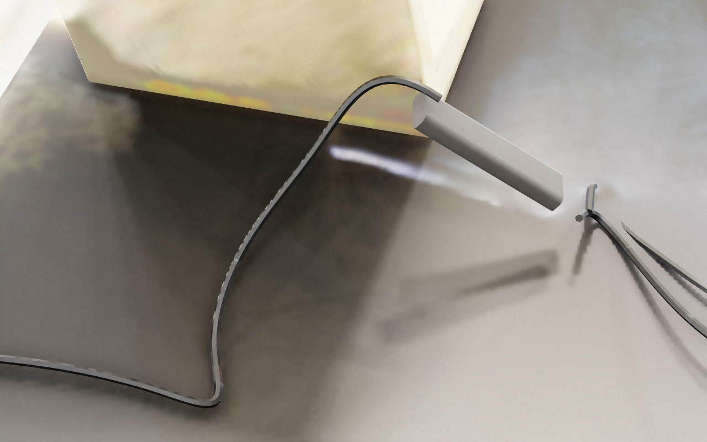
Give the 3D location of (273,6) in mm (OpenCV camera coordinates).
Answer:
(-20, -53, 546)

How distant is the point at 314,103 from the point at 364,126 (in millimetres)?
15

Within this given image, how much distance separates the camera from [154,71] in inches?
23.55

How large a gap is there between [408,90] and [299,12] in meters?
0.043

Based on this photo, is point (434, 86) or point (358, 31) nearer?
point (358, 31)

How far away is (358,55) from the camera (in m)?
0.563

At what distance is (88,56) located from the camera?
1.966 ft

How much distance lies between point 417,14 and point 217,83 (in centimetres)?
7.7

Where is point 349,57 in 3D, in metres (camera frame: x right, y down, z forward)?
(-0.001, -0.042, 0.566)

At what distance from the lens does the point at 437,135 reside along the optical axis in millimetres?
528

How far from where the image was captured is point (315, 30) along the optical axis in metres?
0.554

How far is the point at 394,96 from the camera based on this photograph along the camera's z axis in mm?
580

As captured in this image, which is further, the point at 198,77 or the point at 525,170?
the point at 198,77

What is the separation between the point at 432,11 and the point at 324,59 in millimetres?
55

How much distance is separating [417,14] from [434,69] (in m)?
0.040

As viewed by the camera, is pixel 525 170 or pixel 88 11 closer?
pixel 525 170

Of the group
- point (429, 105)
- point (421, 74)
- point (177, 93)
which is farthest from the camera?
point (177, 93)

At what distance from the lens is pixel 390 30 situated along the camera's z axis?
0.543 m

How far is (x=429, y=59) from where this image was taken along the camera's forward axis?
1.873ft

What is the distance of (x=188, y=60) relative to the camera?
1.932ft

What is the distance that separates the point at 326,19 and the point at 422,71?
1.27 inches

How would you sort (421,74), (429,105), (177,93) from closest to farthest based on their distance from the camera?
(429,105)
(421,74)
(177,93)

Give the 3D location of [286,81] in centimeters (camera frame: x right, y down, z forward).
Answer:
(-1.8, -3.7, 58.7)
